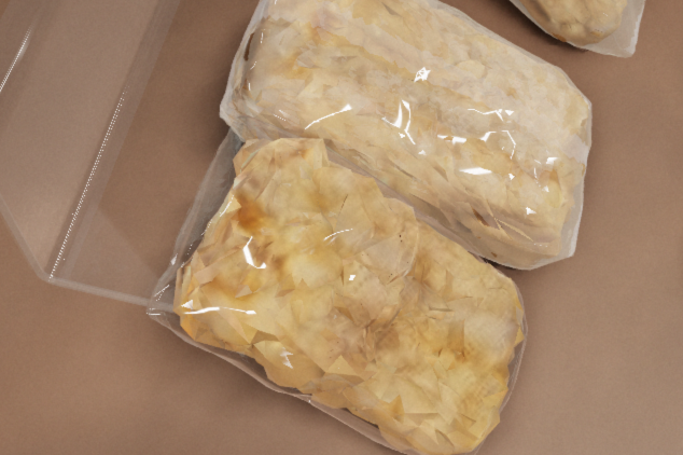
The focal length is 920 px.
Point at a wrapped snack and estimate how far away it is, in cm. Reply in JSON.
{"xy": [415, 304], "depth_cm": 25.0}
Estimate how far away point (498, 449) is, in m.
0.28
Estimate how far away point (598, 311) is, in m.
0.31
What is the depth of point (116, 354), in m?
0.27
